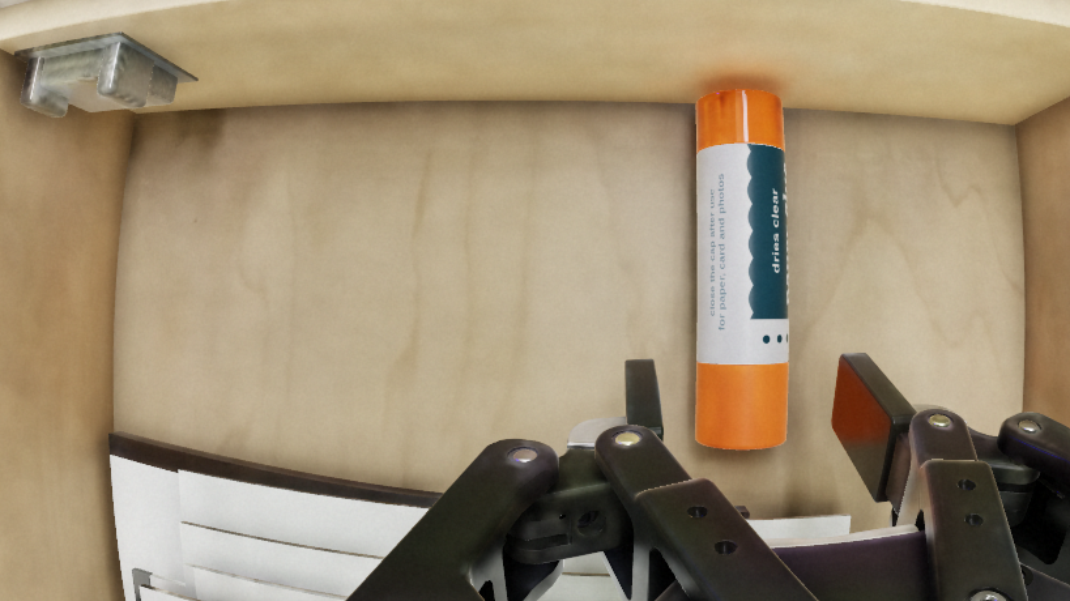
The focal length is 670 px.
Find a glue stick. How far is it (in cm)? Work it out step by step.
Location: (754, 268)
Edges: (742, 89), (742, 364)
Span in pixels = 364 - 89 = 275 px
Actual span ≈ 7.8 cm
Depth = focal length · actual span / span in pixels = 670 · 7.8 / 275 = 19.0 cm
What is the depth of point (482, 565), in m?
0.087
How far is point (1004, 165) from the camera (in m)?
0.211
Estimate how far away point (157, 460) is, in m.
0.194
